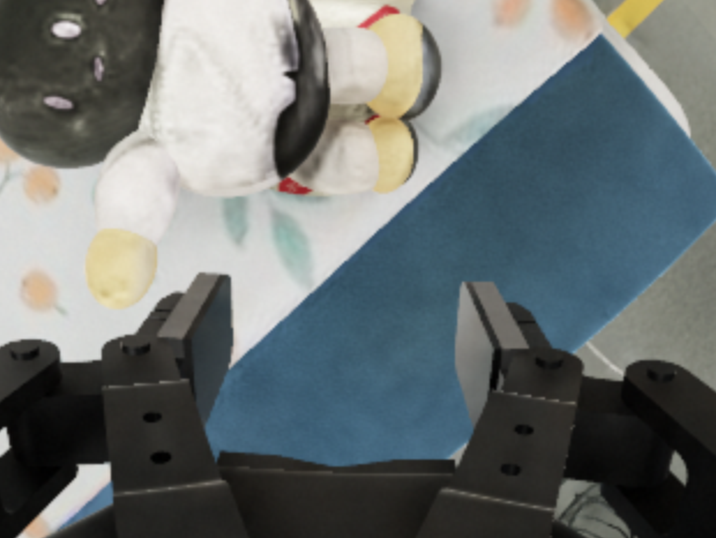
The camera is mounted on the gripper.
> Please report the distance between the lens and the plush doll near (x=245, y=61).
21.6 cm
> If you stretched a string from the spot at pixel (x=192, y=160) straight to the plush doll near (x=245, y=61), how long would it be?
4.0 cm
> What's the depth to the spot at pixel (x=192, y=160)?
23.1 cm
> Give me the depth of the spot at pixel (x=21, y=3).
19.6 cm
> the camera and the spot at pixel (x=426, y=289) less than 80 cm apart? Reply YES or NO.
YES
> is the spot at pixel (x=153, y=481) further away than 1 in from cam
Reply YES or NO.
YES
